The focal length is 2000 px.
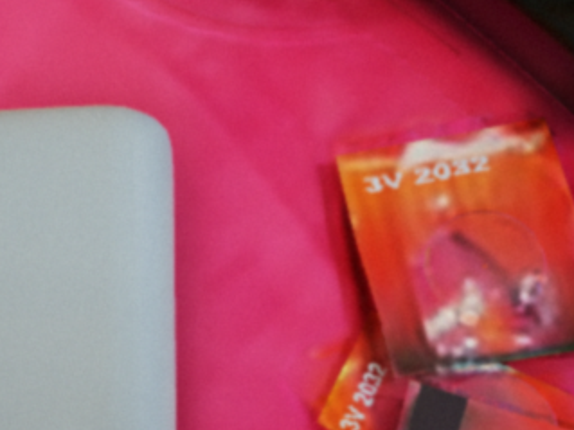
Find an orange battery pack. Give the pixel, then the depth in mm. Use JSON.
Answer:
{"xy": [475, 274], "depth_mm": 385}

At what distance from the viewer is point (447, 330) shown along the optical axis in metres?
0.38

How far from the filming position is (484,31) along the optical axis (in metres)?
0.41

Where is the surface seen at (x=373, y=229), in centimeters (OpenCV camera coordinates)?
(1.7, 0.3, 39.4)

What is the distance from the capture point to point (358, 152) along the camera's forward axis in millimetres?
403

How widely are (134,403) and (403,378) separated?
5.3 cm

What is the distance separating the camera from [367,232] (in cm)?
39.4

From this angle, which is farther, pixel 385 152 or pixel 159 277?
pixel 385 152

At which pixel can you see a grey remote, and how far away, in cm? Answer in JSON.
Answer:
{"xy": [40, 295], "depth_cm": 37.2}

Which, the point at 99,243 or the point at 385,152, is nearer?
the point at 99,243

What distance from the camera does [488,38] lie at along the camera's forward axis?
1.361 ft

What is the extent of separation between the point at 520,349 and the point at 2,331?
0.10 metres

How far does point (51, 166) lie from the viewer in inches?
15.02

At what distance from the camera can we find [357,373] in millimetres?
381

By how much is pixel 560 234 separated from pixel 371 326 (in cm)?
4.2

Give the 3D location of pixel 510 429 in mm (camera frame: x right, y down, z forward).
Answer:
(41, 39, 369)

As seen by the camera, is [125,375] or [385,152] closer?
[125,375]

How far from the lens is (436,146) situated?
40.4 cm
